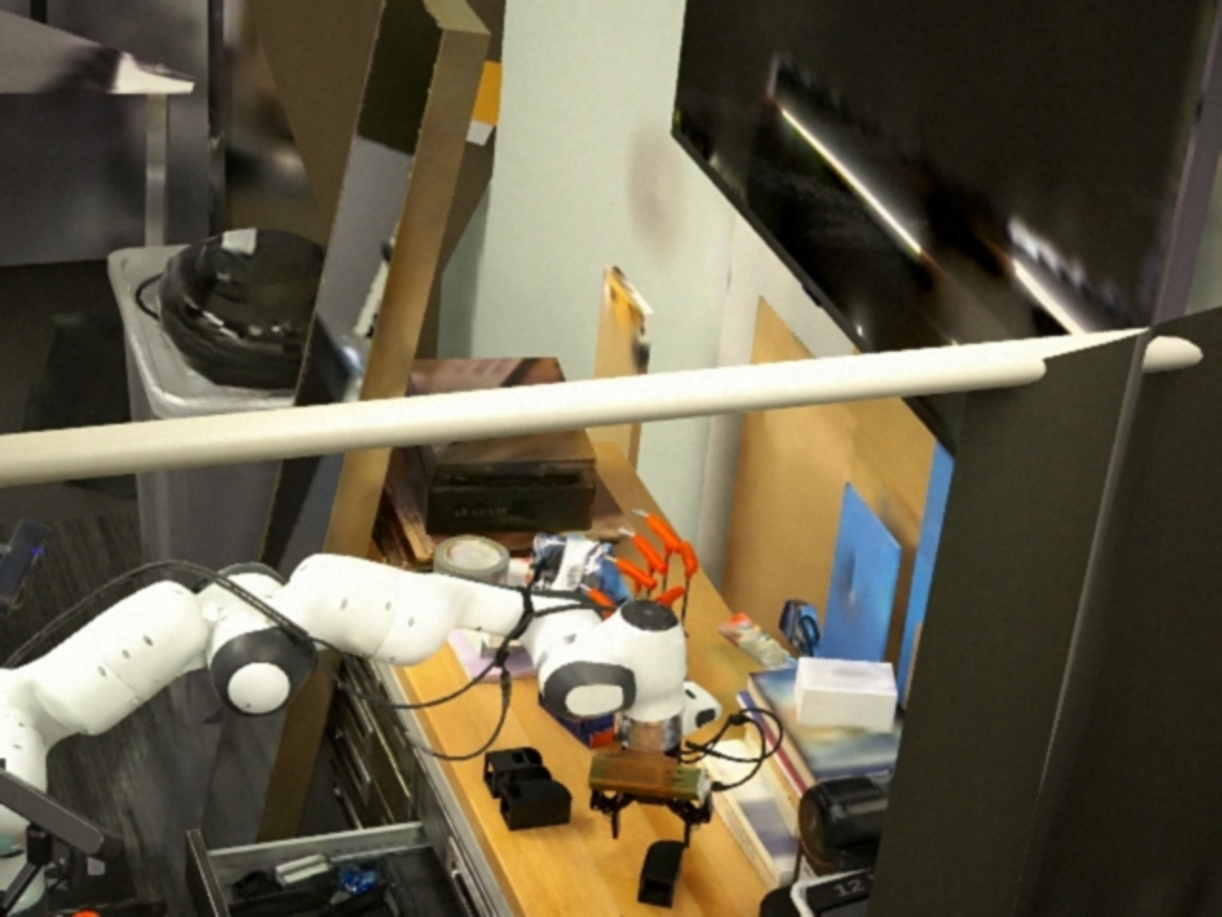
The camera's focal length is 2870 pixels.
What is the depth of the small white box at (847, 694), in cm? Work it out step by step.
Physical size ≈ 13.2 cm
Edge pixels: (794, 691), (897, 698)
Apparent size = √((897 - 794)² + (698 - 691)²) = 103 px
Depth = focal length × physical size / apparent size = 2870 × 13.2 / 103 = 367.8 cm
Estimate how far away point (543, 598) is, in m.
3.472
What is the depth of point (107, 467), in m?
1.910
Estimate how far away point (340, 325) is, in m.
4.166
